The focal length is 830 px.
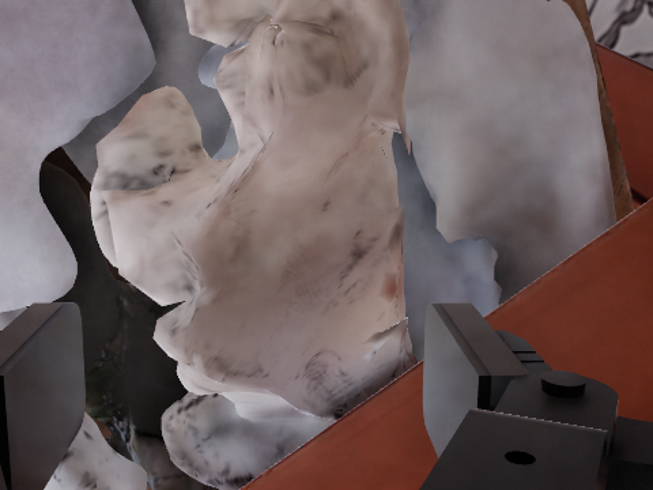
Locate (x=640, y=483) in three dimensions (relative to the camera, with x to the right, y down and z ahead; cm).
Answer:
(3.4, 2.6, 9.1)

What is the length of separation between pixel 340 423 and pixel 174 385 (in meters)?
0.07

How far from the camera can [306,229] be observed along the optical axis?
0.547 feet

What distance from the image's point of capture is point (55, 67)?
0.589ft

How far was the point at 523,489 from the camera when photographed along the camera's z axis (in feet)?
0.21

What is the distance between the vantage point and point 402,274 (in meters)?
0.18

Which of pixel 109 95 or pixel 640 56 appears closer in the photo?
pixel 109 95

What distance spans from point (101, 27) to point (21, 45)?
19 millimetres

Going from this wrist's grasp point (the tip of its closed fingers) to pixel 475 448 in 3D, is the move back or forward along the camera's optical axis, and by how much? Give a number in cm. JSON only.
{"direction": "back", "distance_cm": 6.9}

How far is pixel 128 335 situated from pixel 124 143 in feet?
0.27

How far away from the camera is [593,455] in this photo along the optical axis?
0.07 m

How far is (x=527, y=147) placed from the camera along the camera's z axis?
21.0 centimetres

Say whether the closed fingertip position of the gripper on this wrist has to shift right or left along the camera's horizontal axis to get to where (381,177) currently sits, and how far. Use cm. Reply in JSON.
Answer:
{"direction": "right", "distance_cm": 2.4}

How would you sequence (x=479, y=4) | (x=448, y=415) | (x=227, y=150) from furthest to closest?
(x=227, y=150) > (x=479, y=4) > (x=448, y=415)

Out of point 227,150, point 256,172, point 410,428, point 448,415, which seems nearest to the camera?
point 448,415

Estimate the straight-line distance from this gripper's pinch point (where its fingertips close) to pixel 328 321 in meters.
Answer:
0.04

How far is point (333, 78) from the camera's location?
0.15m

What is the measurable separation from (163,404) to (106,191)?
0.10m

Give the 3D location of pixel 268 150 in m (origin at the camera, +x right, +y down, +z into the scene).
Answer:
(-0.011, -0.018, 0.154)

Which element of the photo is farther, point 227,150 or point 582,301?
point 227,150

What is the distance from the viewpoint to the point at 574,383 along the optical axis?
95 millimetres

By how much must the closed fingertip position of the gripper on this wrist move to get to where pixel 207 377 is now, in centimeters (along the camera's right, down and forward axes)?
(-1.3, 0.8, 3.5)

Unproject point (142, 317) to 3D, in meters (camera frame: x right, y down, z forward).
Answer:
(-0.053, 0.021, 0.235)

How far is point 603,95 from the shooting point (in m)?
0.22

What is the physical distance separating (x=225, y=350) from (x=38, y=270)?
59 millimetres

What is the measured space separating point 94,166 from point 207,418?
2.86 inches
